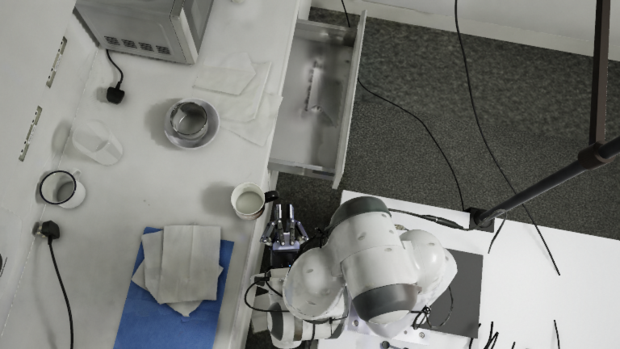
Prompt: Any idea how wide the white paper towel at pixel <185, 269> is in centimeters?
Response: 15cm

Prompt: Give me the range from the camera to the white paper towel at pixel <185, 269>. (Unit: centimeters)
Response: 124cm

